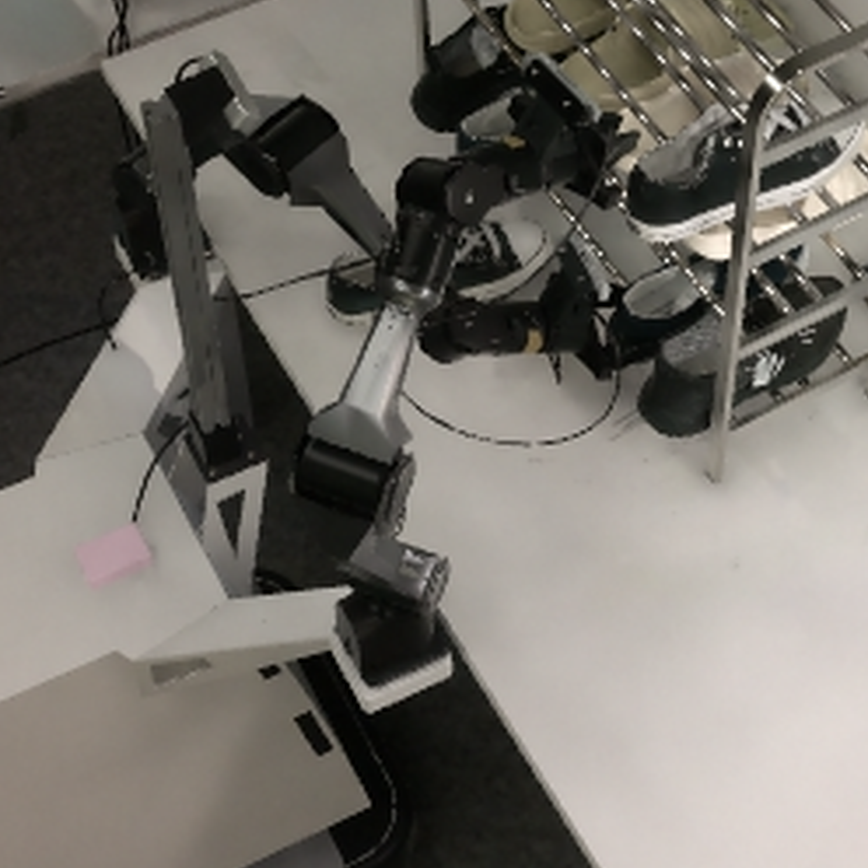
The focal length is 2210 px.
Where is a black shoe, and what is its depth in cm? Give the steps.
Location: (666, 386)
Endpoints: (671, 437), (684, 325)
Apparent size = √((684 − 671)² + (437 − 325)²) = 113 px
Physical size ≈ 12.0 cm
Distance from the camera = focal length × physical size / apparent size = 2210 × 12.0 / 113 = 234.7 cm
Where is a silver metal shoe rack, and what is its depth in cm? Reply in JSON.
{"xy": [855, 113], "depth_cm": 206.1}
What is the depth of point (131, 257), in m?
2.544
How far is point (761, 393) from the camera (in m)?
2.492
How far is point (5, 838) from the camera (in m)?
2.472
